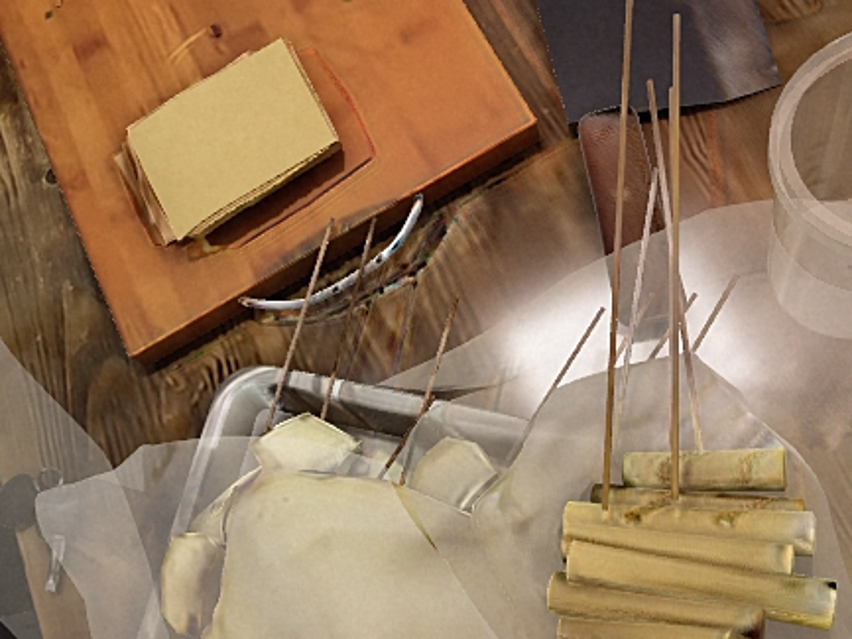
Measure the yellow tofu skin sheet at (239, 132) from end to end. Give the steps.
Actual span ~ 10.2 cm
Endpoints: (151, 185), (308, 91)
Span in the image = sqrt((308 - 151)**2 + (185 - 91)**2) = 183 px
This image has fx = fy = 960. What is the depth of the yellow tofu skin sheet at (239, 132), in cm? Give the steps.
Depth = focal length * actual span / span in the image = 960 * 10.2 / 183 = 53.5 cm
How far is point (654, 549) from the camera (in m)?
0.370
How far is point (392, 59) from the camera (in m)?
0.535
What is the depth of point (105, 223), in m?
0.557
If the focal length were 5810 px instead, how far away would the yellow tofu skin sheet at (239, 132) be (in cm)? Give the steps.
Depth = focal length * actual span / span in the image = 5810 * 10.2 / 183 = 323.8 cm
